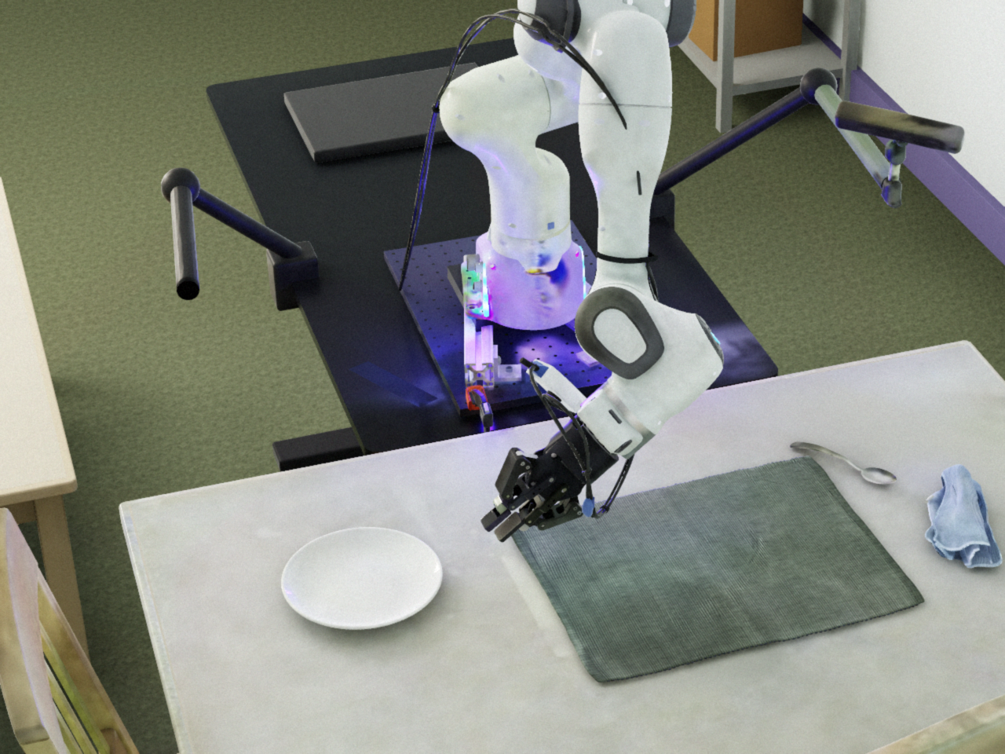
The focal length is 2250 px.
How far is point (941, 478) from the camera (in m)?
2.89
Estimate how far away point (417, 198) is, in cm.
316.5
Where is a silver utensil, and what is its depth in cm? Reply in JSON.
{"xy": [876, 477], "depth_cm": 292.6}
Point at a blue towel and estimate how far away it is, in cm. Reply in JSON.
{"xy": [956, 519], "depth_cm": 278.8}
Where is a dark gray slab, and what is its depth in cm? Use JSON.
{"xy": [350, 105], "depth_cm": 388.0}
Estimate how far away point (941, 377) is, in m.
3.12
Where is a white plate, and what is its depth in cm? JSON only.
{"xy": [394, 586], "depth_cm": 275.3}
